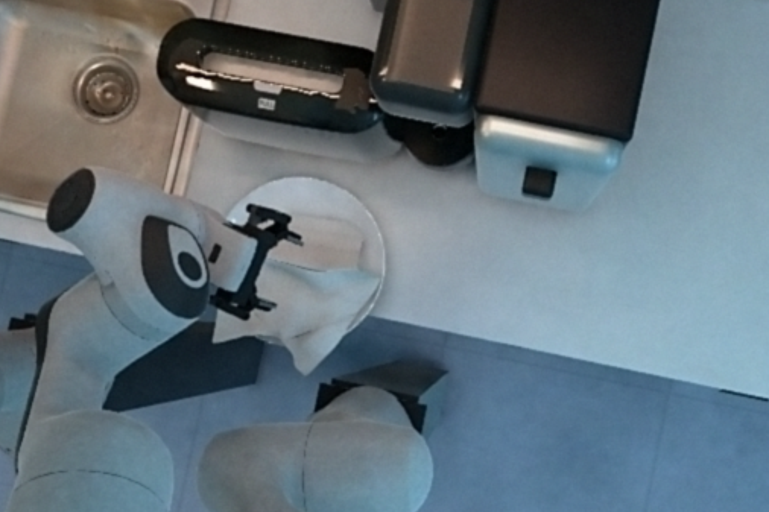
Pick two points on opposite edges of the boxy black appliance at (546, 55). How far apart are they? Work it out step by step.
Real size ~ 18.1 cm
Endpoints: (486, 43), (645, 75)
Size in pixels = sqrt((645 - 486)**2 + (75 - 43)**2) = 162 px
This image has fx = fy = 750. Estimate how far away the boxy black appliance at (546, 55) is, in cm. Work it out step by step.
Depth = focal length * real size / size in pixels = 750 * 18.1 / 162 = 83.8 cm
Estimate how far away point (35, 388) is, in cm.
69.2
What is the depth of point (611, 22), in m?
0.84
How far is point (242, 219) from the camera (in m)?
1.13
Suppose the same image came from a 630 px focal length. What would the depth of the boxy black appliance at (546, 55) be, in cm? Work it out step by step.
Depth = focal length * real size / size in pixels = 630 * 18.1 / 162 = 70.4 cm
